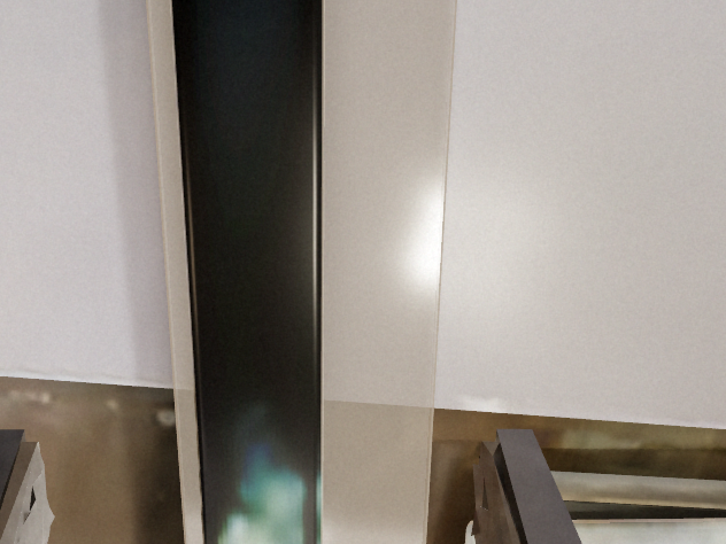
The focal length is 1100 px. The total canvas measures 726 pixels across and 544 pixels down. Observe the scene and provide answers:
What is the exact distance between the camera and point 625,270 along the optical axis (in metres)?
0.234

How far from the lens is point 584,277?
23.4 cm

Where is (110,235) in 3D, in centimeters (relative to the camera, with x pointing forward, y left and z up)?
(22.2, 5.2, 0.7)

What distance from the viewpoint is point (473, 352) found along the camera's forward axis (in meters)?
0.242

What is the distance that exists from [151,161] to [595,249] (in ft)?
0.305

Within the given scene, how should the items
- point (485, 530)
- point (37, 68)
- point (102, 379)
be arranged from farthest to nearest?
1. point (102, 379)
2. point (37, 68)
3. point (485, 530)

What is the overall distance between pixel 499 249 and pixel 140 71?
3.21 inches

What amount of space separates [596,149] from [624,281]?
32mm

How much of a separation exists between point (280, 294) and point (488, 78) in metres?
0.058

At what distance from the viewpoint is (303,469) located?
0.778ft

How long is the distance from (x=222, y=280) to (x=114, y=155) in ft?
0.108

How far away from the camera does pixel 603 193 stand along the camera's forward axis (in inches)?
8.85

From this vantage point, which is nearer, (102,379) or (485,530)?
(485,530)

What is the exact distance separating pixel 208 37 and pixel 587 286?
98 mm

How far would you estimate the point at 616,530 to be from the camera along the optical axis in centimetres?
25.3

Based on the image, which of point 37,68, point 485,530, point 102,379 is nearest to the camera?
point 485,530

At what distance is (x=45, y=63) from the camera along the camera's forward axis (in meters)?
0.203

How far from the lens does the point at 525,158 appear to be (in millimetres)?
220

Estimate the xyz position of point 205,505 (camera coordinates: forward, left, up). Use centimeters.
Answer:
(24.1, 3.5, -5.1)

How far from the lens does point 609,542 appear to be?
10.01 inches

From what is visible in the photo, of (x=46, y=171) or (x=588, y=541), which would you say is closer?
(x=46, y=171)

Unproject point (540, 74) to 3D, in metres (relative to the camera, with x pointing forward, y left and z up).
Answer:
(0.211, -0.034, 0.038)
